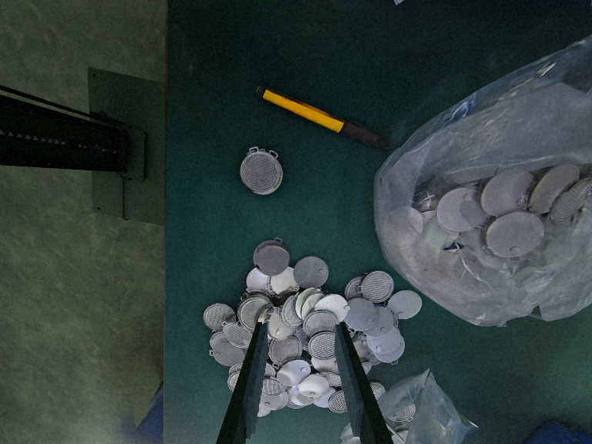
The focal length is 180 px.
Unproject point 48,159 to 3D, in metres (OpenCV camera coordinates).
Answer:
(-0.634, -0.161, 0.466)

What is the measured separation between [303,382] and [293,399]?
0.121 ft

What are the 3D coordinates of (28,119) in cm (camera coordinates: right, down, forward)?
(-62.3, -23.8, 42.4)

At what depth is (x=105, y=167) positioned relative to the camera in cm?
57.5

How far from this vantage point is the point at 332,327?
212 mm

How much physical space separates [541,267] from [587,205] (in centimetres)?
6.4

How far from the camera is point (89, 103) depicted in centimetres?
64.0

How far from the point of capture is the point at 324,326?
0.694 ft

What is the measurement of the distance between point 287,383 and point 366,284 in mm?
158

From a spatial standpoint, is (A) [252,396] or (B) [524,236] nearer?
(A) [252,396]

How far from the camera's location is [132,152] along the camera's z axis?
65.8 cm

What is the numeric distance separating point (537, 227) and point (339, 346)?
0.20 metres

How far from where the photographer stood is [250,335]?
0.713 ft

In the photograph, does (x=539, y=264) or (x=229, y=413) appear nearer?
(x=229, y=413)

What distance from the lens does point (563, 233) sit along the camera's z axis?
0.16m

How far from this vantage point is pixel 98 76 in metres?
0.62

